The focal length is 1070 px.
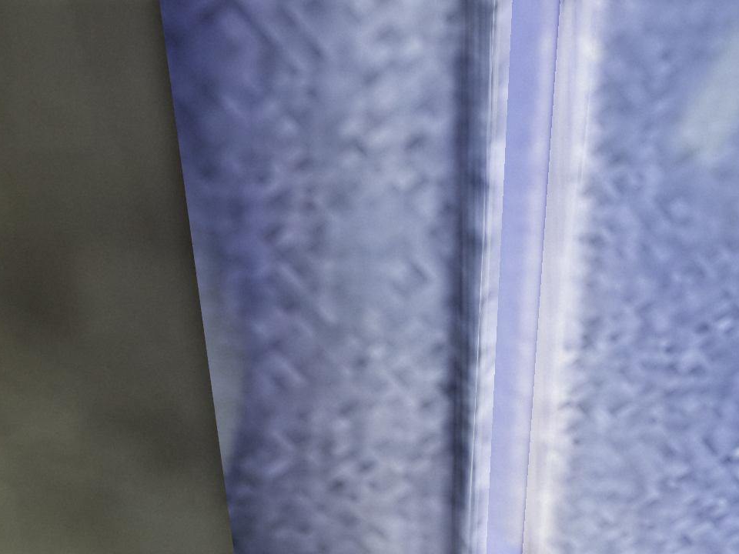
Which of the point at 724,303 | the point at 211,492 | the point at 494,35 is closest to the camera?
the point at 494,35

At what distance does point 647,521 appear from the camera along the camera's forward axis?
96 mm

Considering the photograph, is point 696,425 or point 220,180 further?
point 696,425

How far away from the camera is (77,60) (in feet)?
0.286

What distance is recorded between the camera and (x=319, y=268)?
6.7cm

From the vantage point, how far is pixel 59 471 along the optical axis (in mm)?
107

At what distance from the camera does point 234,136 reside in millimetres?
63

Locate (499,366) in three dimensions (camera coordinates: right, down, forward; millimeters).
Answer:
(9, 6, 72)

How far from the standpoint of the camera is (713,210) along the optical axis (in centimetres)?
8.1

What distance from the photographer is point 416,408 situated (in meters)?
0.072

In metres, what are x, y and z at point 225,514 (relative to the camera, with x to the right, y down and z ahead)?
(-0.015, 0.024, 0.109)

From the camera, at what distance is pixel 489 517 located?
0.077 meters

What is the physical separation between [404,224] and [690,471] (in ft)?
0.141

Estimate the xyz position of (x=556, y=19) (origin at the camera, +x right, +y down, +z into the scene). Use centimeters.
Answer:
(1.3, -1.8, 7.3)

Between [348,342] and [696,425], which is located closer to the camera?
[348,342]

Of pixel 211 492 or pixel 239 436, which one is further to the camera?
pixel 211 492

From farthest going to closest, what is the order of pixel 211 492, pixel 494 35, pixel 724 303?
pixel 211 492 → pixel 724 303 → pixel 494 35

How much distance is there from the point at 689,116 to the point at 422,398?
0.029 metres

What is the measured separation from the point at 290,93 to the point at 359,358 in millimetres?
18

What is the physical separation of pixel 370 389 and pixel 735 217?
32mm

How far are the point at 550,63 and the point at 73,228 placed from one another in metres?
0.045

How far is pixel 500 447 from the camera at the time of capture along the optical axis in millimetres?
77

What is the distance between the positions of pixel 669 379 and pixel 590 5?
33 mm
